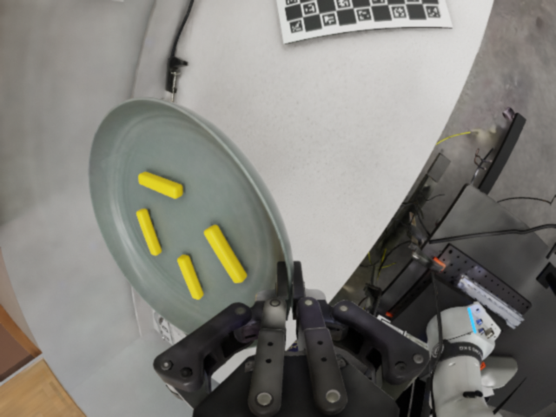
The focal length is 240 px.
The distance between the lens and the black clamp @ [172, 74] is 19.9in.
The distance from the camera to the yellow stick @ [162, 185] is 7.4in.
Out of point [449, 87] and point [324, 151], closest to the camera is point [449, 87].
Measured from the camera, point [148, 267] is 10.8in away.
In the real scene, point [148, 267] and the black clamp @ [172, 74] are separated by 18.8in, point to point.
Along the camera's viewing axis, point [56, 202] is 16.7in out.
